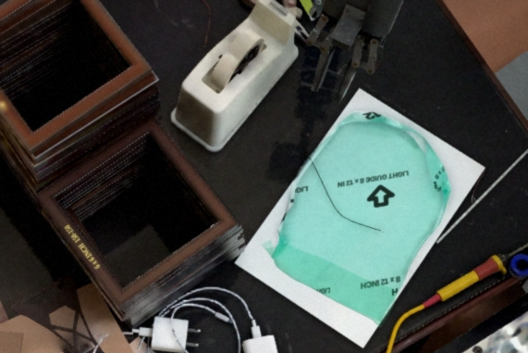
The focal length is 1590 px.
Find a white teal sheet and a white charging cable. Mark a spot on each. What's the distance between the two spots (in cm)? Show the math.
White teal sheet: pixel (327, 259), depth ≈ 212.2 cm
White charging cable: pixel (232, 321), depth ≈ 209.2 cm
Difference across the image ≈ 15.1 cm
Depth difference = 212.2 - 209.2 = 3.0 cm
Distance = √(difference across the image² + depth difference²) = √(15.1² + 3.0²) = 15.4 cm
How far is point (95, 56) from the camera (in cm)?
203.3
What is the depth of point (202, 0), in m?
2.235
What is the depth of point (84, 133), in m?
1.920
